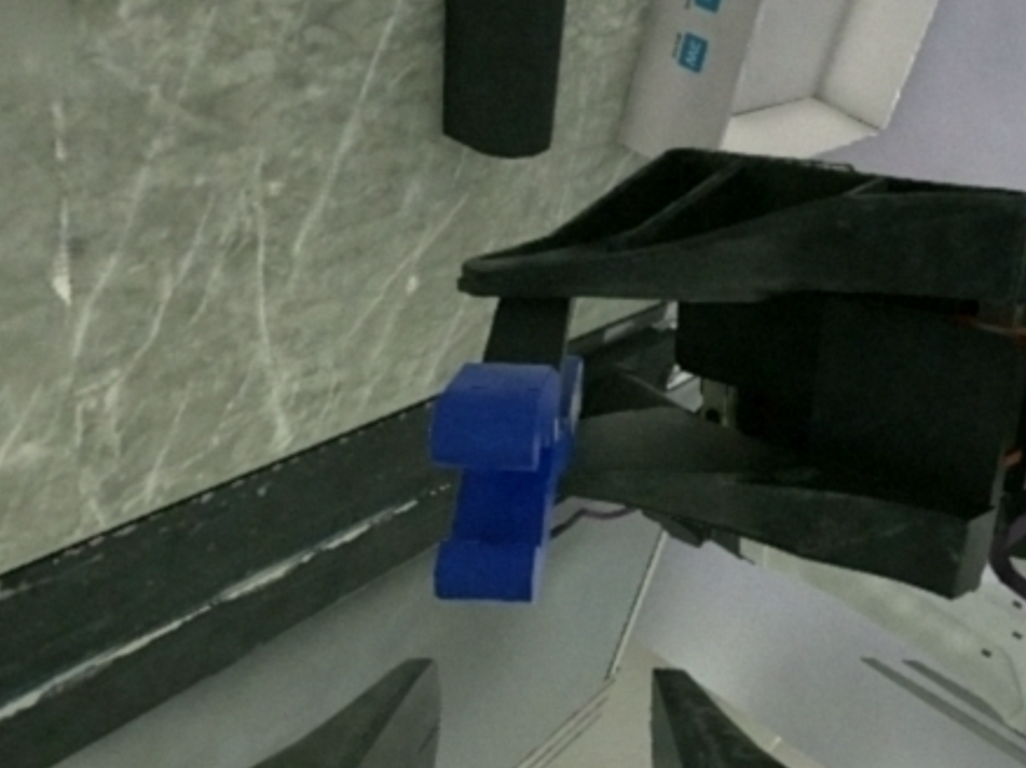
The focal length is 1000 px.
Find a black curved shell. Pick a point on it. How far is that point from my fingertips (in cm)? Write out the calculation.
Where the fingertips would meet: at (524, 651), depth ≈ 14.2 cm
Black curved shell: at (521, 87), depth ≈ 41.3 cm
Forward = object depth - fingertip depth = 41.3 - 14.2 = 27.1 cm
Right of the fingertips ≈ -2.0 cm
Down from the fingertips ≈ -18.9 cm
Distance = √(forward² + right² + down²) = √(27.1² + (-2.0)² + (-18.9)²) = 33.1 cm
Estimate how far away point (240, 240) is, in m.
0.383
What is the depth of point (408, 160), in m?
0.436
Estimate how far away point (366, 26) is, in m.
0.379
